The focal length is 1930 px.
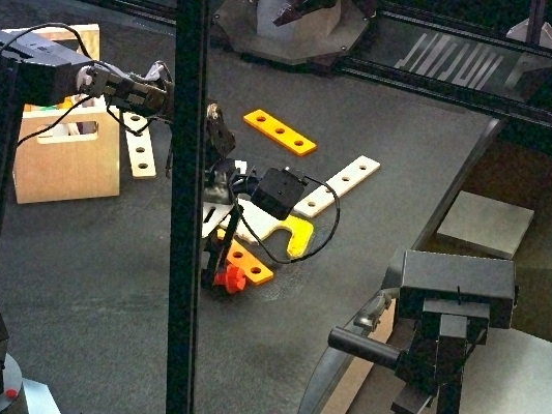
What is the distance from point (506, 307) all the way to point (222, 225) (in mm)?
754

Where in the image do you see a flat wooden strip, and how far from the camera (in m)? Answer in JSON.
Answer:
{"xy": [135, 144], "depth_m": 2.485}

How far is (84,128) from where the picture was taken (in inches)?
94.81

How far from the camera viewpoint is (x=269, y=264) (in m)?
2.309

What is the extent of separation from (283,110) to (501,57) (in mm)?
347

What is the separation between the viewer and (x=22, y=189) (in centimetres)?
236.6

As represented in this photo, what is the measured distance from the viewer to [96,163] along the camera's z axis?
93.13 inches

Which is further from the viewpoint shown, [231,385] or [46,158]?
[46,158]

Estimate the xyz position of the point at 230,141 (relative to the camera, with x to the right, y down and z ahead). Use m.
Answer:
(-0.051, -0.074, 2.162)

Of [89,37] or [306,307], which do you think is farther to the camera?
[89,37]

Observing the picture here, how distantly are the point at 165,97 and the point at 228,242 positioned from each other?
0.930 feet

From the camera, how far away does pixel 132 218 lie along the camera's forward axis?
2366 mm

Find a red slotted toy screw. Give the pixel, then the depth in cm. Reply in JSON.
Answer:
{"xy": [231, 284], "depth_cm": 224.3}

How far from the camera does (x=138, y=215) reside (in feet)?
7.783

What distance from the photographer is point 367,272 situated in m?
2.306

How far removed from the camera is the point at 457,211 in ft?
8.918

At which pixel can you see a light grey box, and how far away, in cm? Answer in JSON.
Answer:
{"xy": [491, 220], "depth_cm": 270.5}

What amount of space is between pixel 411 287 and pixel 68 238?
76.7 centimetres

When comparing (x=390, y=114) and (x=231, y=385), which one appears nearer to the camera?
(x=231, y=385)

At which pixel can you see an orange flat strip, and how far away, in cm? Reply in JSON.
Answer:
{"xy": [283, 138], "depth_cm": 251.4}

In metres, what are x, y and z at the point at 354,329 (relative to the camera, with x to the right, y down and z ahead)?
(0.091, 0.141, 2.222)
